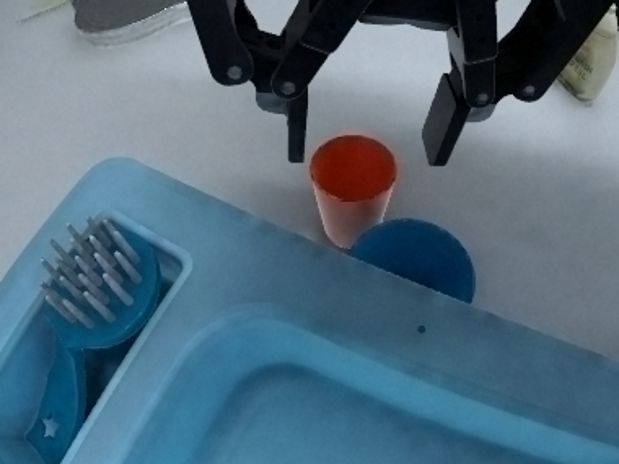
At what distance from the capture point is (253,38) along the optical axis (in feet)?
0.429

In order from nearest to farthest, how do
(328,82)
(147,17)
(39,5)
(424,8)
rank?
1. (424,8)
2. (328,82)
3. (147,17)
4. (39,5)

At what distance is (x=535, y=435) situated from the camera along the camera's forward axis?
10.3 cm

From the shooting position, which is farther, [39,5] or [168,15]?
[39,5]

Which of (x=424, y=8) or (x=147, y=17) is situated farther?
(x=147, y=17)

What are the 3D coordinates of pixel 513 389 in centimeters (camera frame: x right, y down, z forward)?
(5.2, 4.3, 9.6)

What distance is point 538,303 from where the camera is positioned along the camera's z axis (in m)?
0.204

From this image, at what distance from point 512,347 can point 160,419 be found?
99 mm

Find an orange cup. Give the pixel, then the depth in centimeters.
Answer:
(346, 186), 23.2 centimeters

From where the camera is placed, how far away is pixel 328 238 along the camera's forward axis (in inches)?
9.25

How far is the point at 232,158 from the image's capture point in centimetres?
26.9

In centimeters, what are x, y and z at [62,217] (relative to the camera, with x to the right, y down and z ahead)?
(-8.9, -0.3, 13.4)

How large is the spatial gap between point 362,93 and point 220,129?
0.106 meters

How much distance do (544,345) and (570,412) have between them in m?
0.021

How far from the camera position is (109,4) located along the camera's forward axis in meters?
0.364

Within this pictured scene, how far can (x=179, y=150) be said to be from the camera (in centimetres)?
27.6

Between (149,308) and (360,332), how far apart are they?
59 mm

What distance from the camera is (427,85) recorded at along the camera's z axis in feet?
0.968

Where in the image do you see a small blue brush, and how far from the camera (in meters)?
[111, 262], 0.119 meters
